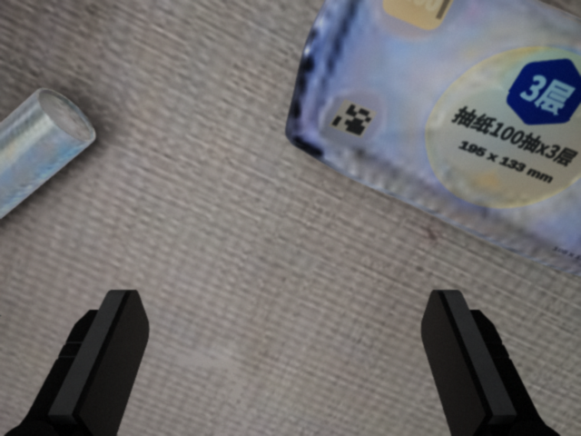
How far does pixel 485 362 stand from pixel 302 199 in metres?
0.21

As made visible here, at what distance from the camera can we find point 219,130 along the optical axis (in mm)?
278

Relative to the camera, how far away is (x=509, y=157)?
202mm

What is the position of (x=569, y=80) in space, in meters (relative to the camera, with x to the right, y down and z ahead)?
(0.136, -0.067, 0.191)

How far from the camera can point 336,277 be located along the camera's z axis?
1.027 ft

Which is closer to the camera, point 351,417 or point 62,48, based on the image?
point 62,48

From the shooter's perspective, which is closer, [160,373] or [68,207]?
[68,207]

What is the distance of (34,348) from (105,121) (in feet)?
0.68

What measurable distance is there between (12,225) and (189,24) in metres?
0.20

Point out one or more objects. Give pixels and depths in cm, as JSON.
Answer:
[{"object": "clear tube", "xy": [25, 138], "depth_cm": 23.7}]

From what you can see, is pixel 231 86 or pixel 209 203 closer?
pixel 231 86

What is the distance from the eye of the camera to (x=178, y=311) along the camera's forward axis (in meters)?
0.32

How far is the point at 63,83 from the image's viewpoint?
0.880 ft

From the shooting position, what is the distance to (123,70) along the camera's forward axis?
0.872ft

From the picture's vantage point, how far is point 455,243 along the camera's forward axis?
0.30m

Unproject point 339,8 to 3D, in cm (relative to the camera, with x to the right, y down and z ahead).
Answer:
(2.2, -9.5, 17.8)

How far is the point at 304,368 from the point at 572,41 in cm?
29.0

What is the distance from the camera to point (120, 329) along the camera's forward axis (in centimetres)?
10.2
